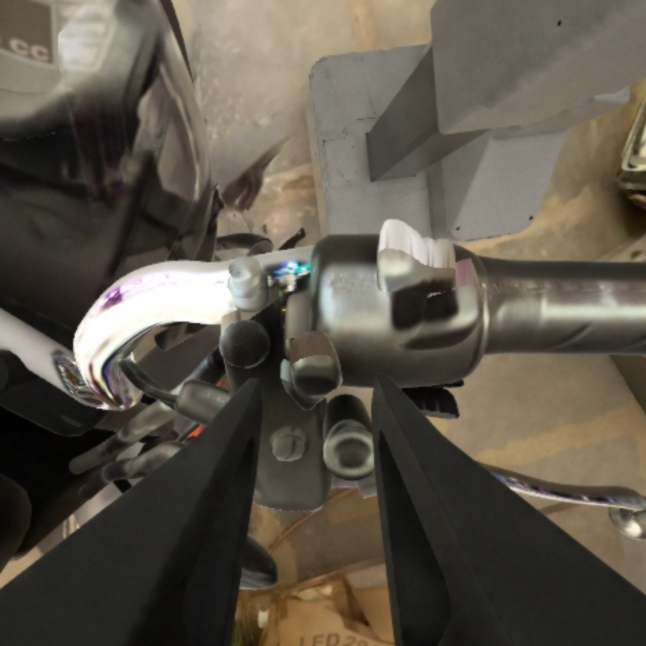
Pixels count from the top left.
Query: how far is it the surface at [37, 82] to the handlebar at [307, 352]
Result: approximately 314 mm
Query: From where this photo was taken, how far away is the handlebar at [307, 352]?
Result: approximately 107 mm
Query: is the surface at [536, 341] closer than 300 mm to the camera
Return a boolean.
Result: true
Query: Less than 110 mm from the camera: is that where the surface at [37, 82] is? Return a boolean.
Result: false
Query: What's the depth to the surface at [153, 315]?
Result: approximately 144 mm
